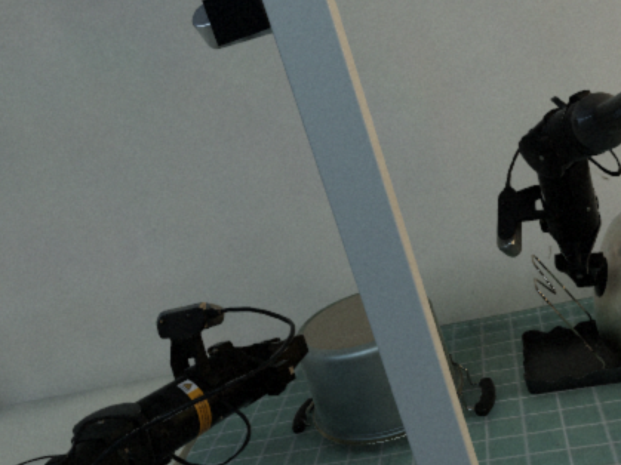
Q1. Compute the norm of the vector from the surface at (383, 57) to the black rack at (589, 363). (Unit: mm) Digits only.
A1. 551

Q2. I need to know: is the surface at (383, 57) nearer the camera than the surface at (572, 213) is? True or false?
A2. false

Q3. camera distance: the black rack at (589, 363) less than the surface at (83, 148)? True or false?
A3. true

Q4. How far back from the lens is the surface at (148, 228)? (Unit: mm) Digits only.
A4. 1306

Q5. The surface at (483, 237) is how far from the camera? (Unit: mm) Digits only.
A5. 1154

Q6. What's the distance to the surface at (365, 21) from the camera position? (Unit: mm) Digits only.
A6. 1077

Q7. Give me the depth of the surface at (504, 307). (Unit: mm) Digits only.
A7. 1189

